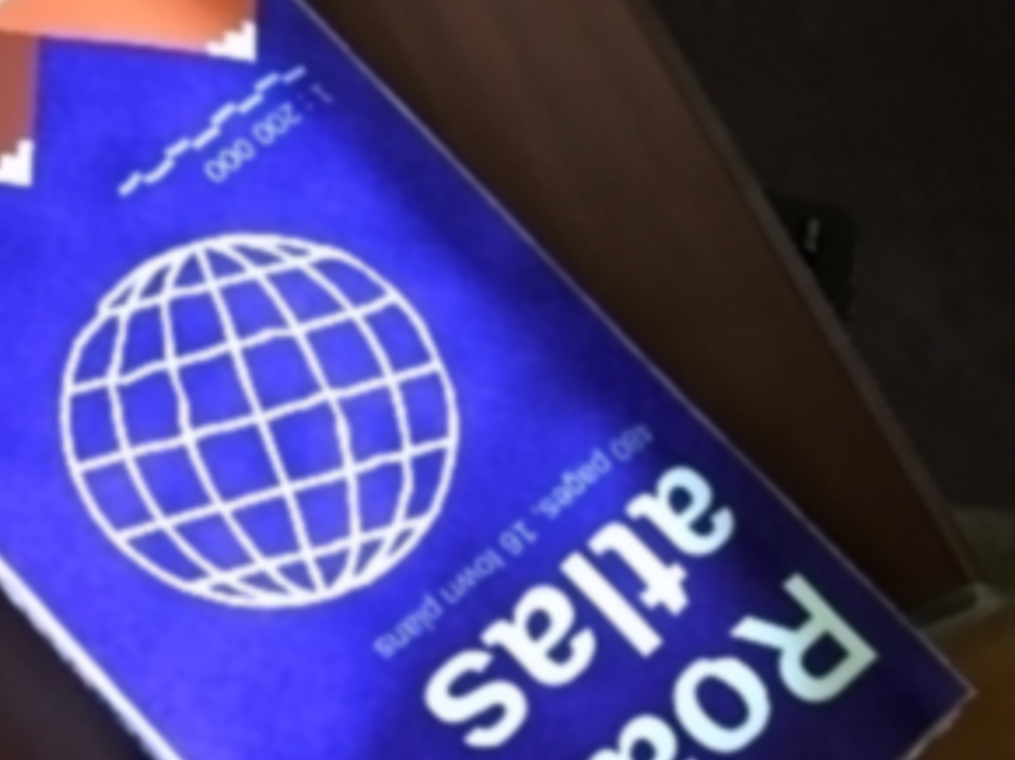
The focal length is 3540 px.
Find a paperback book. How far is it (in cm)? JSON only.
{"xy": [362, 351], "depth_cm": 56.6}
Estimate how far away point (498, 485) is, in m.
0.558
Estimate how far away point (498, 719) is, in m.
0.540
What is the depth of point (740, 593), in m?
0.554
